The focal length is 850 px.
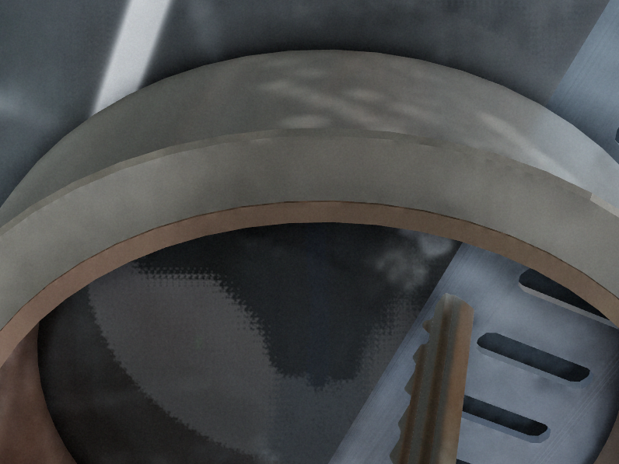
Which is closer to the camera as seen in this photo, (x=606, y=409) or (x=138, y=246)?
(x=138, y=246)

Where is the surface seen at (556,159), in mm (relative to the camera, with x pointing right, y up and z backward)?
(22, 7, -77)

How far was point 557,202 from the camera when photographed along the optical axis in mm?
73

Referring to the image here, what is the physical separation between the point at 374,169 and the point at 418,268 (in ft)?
0.114

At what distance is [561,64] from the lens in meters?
0.091

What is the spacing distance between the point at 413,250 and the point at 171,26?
0.038m

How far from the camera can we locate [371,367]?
11.2cm

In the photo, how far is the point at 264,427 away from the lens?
118 millimetres

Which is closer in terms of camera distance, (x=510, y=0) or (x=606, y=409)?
(x=510, y=0)

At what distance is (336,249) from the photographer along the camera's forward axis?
0.339ft

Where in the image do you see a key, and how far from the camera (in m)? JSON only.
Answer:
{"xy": [424, 420], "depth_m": 0.080}

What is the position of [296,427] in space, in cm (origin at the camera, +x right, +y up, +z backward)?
(-0.2, -2.7, -11.8)

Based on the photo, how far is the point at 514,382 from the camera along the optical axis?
11.6 centimetres

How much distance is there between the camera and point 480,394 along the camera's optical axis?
0.117 metres

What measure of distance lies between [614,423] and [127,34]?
8.1 centimetres

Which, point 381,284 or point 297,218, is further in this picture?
point 381,284

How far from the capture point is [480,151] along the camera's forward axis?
71 mm

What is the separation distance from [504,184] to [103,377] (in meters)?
0.065
